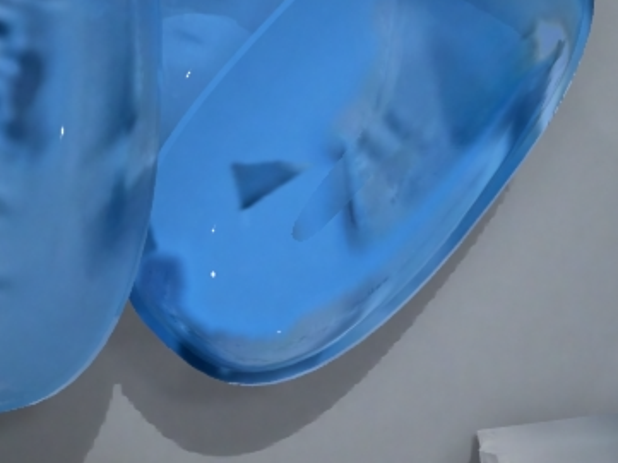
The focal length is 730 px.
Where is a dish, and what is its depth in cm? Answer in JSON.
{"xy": [336, 179], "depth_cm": 15.7}
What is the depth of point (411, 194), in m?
0.153
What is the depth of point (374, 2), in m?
0.168
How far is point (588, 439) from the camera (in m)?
0.122
